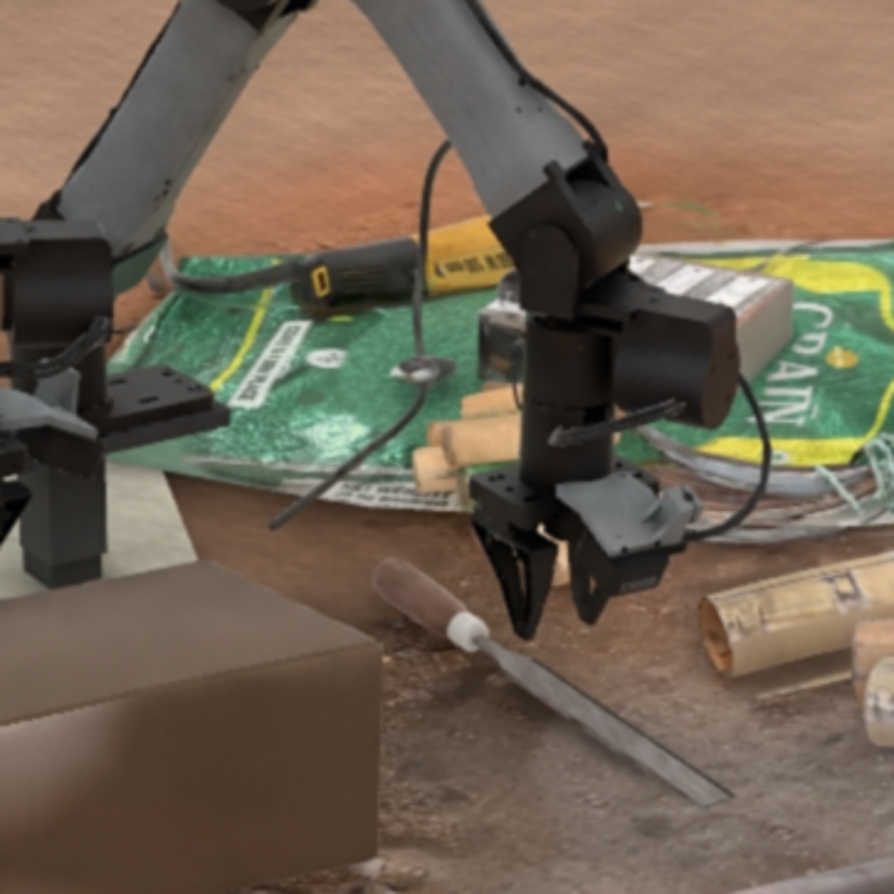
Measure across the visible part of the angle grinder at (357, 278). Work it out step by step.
True span ≈ 5.1 cm
Opposite edges: (352, 247), (362, 309)
Span in pixels = √((362 − 352)² + (309 − 247)²) = 63 px
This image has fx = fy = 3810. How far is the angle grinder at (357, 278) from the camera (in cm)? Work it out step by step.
Distance = focal length × true span ÷ span in pixels = 3810 × 5.1 ÷ 63 = 308.4 cm
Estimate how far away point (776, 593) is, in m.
2.378
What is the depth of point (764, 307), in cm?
279.1
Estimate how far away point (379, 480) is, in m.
2.674
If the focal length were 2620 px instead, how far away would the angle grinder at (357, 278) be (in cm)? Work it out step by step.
Distance = focal length × true span ÷ span in pixels = 2620 × 5.1 ÷ 63 = 212.1 cm
